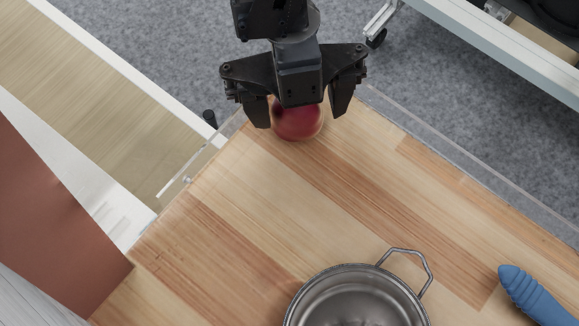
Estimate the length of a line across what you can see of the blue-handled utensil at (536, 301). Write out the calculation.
True size ~ 2.1 cm
Edge pixels: (526, 313), (546, 290)
Size in pixels = sqrt((546 - 526)**2 + (313 - 290)**2) = 30 px
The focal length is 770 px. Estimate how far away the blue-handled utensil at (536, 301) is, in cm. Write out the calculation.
Depth = focal length * true size / size in pixels = 770 * 2.1 / 30 = 53.9 cm
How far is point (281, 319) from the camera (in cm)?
52.3
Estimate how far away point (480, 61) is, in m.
1.307
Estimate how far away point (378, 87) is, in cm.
128.0
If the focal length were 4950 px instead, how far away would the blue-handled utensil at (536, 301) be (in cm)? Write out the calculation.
Depth = focal length * true size / size in pixels = 4950 * 2.1 / 30 = 346.5 cm
